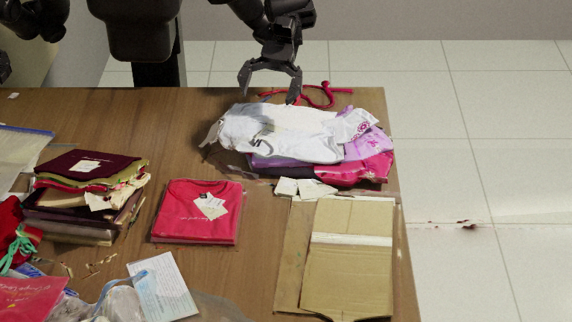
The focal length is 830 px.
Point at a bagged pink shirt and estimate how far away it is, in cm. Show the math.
Location: (217, 209)
Opposite edges: (159, 208), (241, 214)
Span in the image = √((241 − 159)² + (214 − 208)²) = 82 px
Physical span ≈ 19.8 cm
Distance = focal length × physical span ÷ span in the image = 830 × 19.8 ÷ 82 = 200.4 cm
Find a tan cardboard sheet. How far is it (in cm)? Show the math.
Location: (363, 290)
Opposite edges: (306, 259), (391, 260)
Span in the image = √((391 − 306)² + (260 − 259)²) = 85 px
Physical span ≈ 19.0 cm
Distance = focal length × physical span ÷ span in the image = 830 × 19.0 ÷ 85 = 185.5 cm
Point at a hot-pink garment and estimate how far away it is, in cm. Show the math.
Location: (347, 176)
Opposite edges: (298, 183), (390, 168)
Span in the image = √((390 − 298)² + (183 − 168)²) = 93 px
Physical span ≈ 23.6 cm
Distance = focal length × physical span ÷ span in the image = 830 × 23.6 ÷ 93 = 210.6 cm
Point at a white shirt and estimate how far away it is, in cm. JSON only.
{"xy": [286, 117], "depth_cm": 224.0}
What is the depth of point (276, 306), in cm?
176.5
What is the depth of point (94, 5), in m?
2.269
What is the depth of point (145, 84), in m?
2.657
